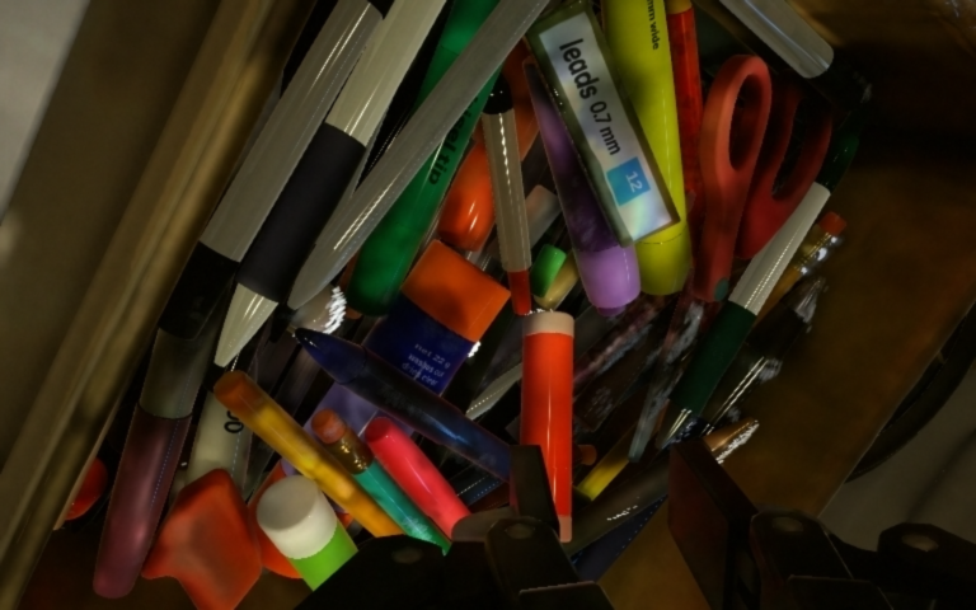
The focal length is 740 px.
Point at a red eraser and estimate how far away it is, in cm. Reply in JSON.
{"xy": [225, 552], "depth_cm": 18.6}
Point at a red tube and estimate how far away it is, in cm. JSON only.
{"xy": [539, 426], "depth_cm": 21.6}
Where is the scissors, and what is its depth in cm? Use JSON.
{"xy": [741, 228], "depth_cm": 21.9}
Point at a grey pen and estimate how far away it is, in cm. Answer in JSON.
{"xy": [224, 231], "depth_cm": 14.9}
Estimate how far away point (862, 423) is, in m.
0.219
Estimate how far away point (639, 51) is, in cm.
17.9
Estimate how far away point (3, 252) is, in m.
0.196
